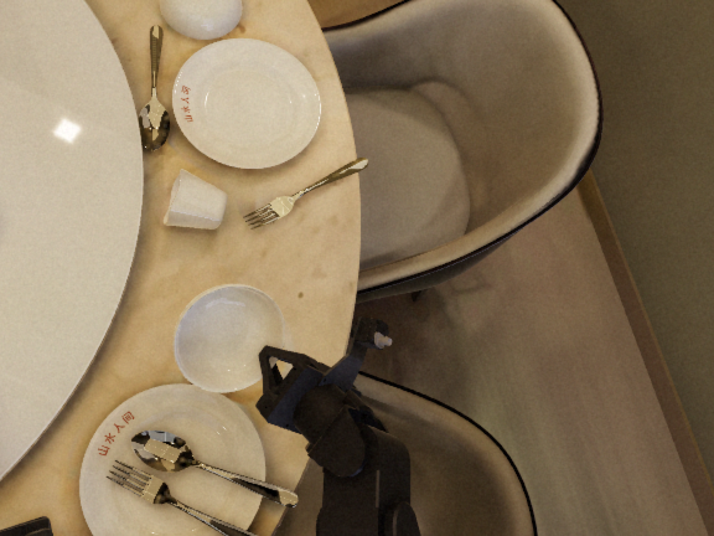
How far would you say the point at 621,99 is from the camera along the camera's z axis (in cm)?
166.5

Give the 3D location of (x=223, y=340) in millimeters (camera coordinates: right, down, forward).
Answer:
(-146, 79, 667)

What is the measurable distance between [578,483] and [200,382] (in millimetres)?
1305

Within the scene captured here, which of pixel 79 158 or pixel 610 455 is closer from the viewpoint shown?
pixel 79 158

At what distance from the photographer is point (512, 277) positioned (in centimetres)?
174.6

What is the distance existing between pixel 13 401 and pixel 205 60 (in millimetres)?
504

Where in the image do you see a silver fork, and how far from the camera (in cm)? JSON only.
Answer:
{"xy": [155, 485], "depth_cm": 68.9}

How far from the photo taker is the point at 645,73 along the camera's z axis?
61.91 inches

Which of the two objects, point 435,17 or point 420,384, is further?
point 420,384

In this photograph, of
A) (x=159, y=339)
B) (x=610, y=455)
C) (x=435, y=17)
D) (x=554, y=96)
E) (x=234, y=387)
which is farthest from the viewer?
(x=610, y=455)

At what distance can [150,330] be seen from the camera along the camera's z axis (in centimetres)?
75.0

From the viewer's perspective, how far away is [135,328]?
0.746 metres

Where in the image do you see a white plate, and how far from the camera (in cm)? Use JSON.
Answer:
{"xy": [237, 118], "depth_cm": 85.1}

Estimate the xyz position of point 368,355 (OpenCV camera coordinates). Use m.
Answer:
(0.030, 0.226, 1.590)

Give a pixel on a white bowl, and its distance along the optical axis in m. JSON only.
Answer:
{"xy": [243, 328], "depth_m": 0.673}

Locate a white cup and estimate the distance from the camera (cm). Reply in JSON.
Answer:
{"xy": [202, 206], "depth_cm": 75.3}

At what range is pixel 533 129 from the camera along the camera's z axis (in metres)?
1.111

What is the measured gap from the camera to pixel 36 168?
0.749 metres

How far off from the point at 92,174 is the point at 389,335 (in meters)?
0.997

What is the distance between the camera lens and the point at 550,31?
1036 millimetres

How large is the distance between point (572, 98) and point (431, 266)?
1.162 feet

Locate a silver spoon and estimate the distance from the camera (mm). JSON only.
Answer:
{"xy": [153, 454], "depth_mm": 699}
